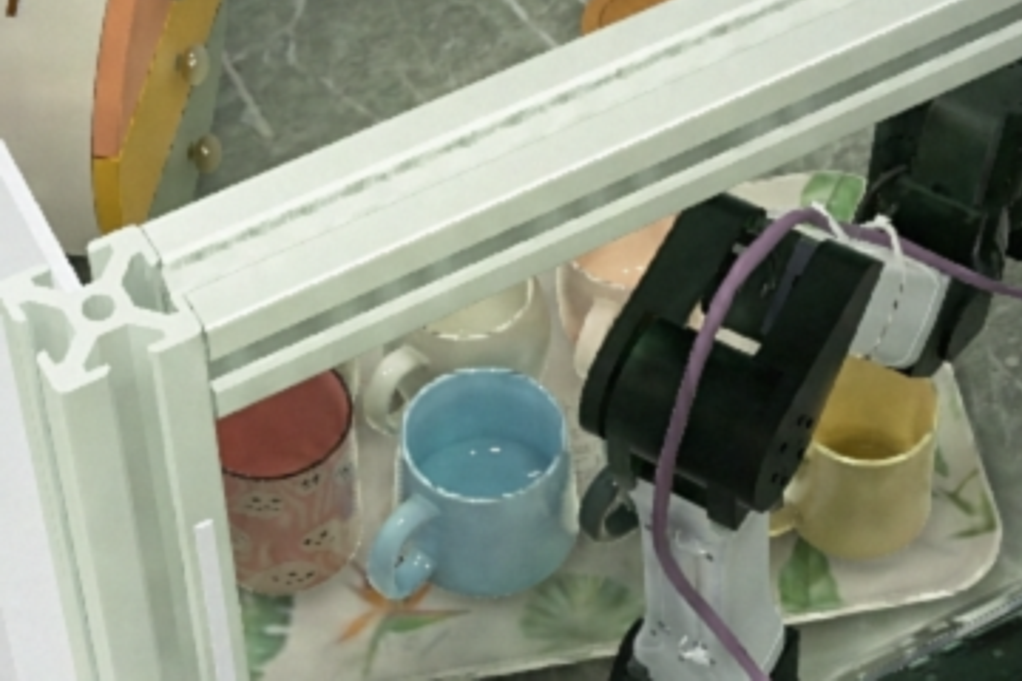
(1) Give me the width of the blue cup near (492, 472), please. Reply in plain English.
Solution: Looks like 0.3 ft.
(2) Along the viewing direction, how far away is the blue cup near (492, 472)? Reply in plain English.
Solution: Roughly 6.8 ft.
